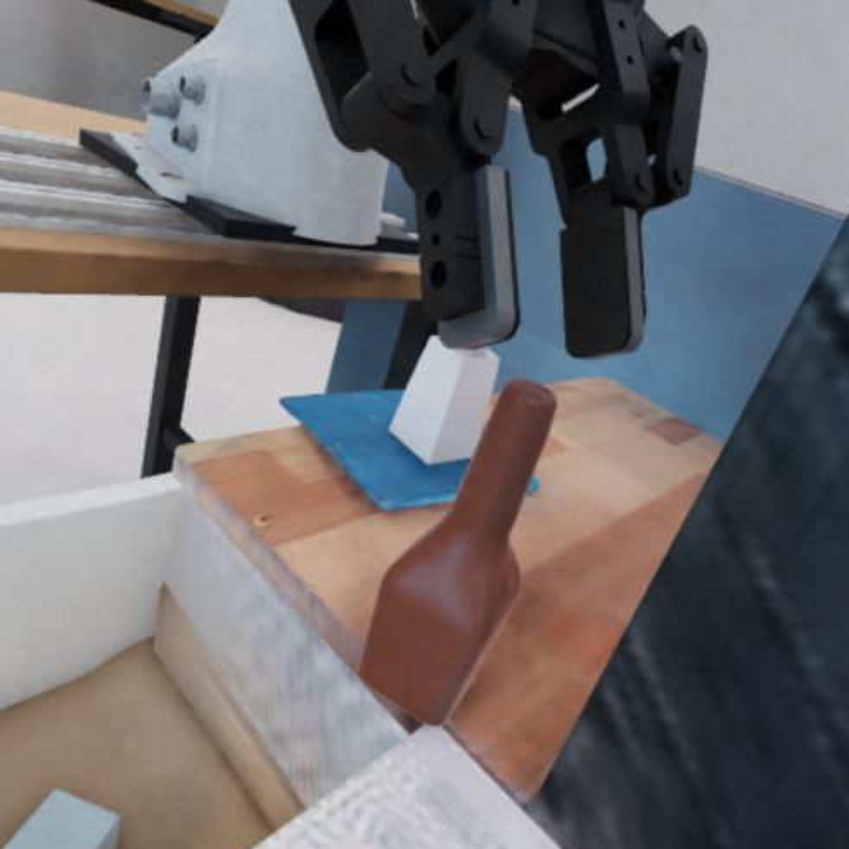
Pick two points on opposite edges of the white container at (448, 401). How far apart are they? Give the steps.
Physical size ≈ 4.2 cm
Opposite edges: (408, 385), (485, 416)
Size in the image = √((485 − 408)² + (416 − 385)²) = 83 px
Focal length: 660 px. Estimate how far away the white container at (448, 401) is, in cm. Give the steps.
Distance = focal length × physical size ÷ size in the image = 660 × 4.2 ÷ 83 = 33.4 cm
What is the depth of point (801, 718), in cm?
13.1
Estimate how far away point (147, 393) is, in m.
1.348
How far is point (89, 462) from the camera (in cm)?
109.4
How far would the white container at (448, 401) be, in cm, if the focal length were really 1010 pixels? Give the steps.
Distance = focal length × physical size ÷ size in the image = 1010 × 4.2 ÷ 83 = 51.1 cm
